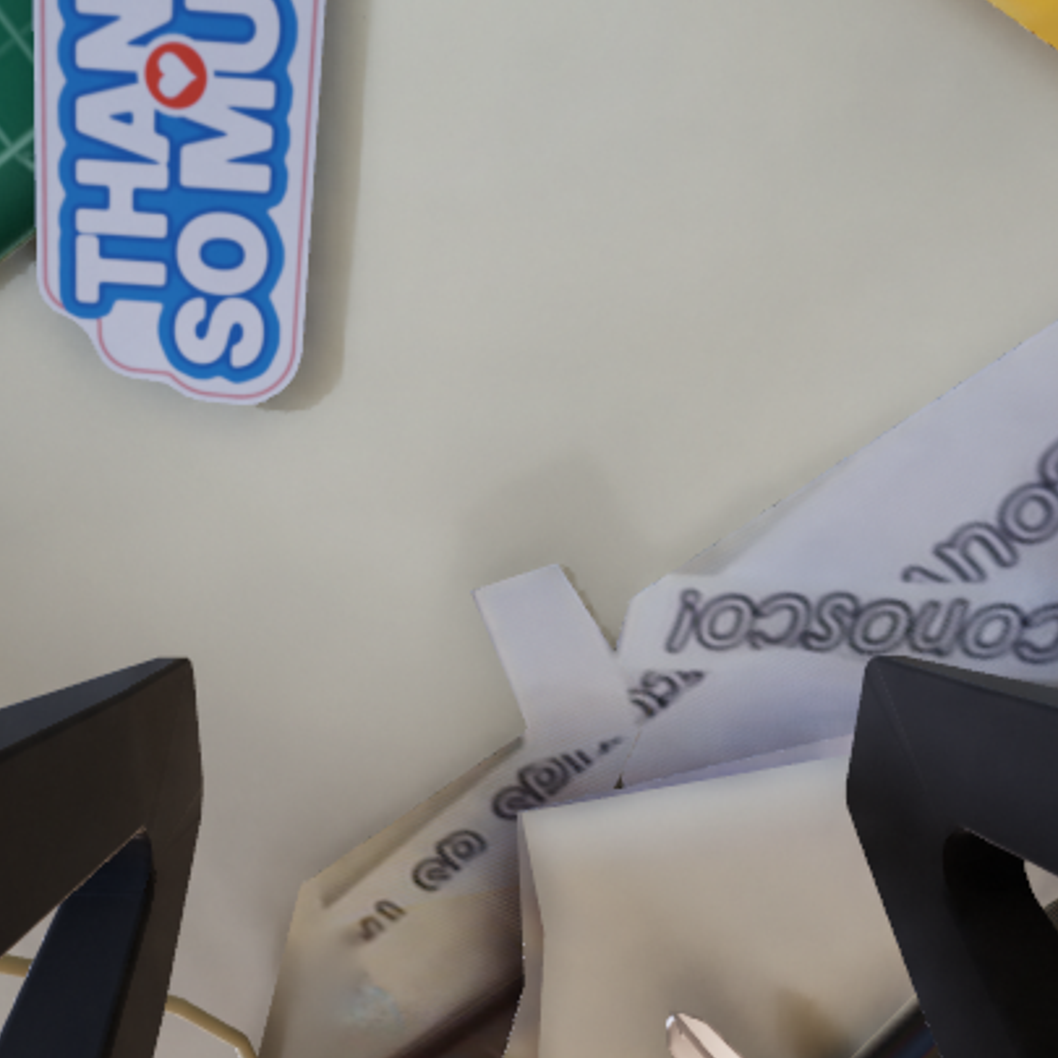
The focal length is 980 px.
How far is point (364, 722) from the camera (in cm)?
16.2
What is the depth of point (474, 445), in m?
0.148
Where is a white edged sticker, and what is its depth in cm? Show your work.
Location: (137, 165)
Opposite edges: (34, 30), (321, 47)
Apparent size = √((321 − 34)² + (47 − 30)²) = 288 px
True size ≈ 3.8 cm
Depth = focal length × true size ÷ apparent size = 980 × 3.8 ÷ 288 = 12.9 cm
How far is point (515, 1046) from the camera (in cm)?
17.9
